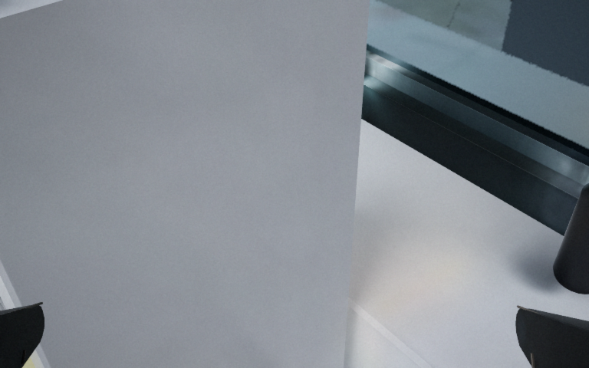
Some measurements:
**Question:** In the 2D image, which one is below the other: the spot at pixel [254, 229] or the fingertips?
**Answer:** the fingertips

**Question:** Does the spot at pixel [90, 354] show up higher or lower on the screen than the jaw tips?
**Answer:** lower

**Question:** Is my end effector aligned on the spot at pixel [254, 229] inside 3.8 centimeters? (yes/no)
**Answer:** no

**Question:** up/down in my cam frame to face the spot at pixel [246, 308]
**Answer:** down

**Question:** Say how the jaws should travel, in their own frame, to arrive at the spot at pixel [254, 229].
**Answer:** 3.0 centimeters left, 5.4 centimeters down and 36.8 centimeters forward

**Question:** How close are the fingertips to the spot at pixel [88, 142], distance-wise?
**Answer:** 25.8 centimeters

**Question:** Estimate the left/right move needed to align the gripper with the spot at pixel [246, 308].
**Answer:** 4.1 centimeters left

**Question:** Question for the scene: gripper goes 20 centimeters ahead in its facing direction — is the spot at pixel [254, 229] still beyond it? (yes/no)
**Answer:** yes

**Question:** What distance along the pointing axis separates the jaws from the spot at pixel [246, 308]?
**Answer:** 41.0 centimeters

